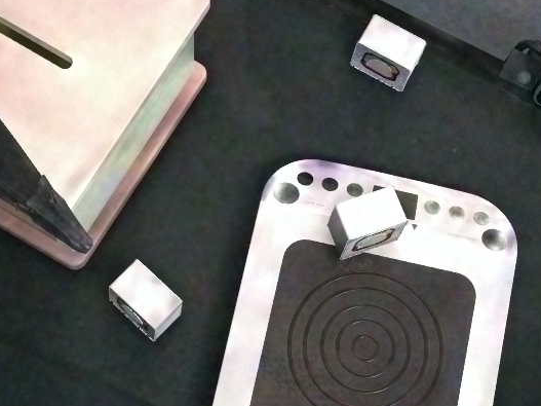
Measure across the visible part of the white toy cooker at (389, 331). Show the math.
True span: about 15.5 cm
Opposite edges: (237, 297), (500, 356)
Span in pixels = sqrt((500 - 237)^2 + (356 - 297)^2) = 270 px
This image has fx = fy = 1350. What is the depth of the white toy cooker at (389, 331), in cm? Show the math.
Depth = focal length * true span / span in pixels = 1350 * 15.5 / 270 = 77.5 cm
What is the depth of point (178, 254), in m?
0.806
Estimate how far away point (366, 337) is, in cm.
77.0
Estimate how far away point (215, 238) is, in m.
0.812
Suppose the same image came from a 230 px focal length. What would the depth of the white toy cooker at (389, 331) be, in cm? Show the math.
Depth = focal length * true span / span in pixels = 230 * 15.5 / 270 = 13.2 cm
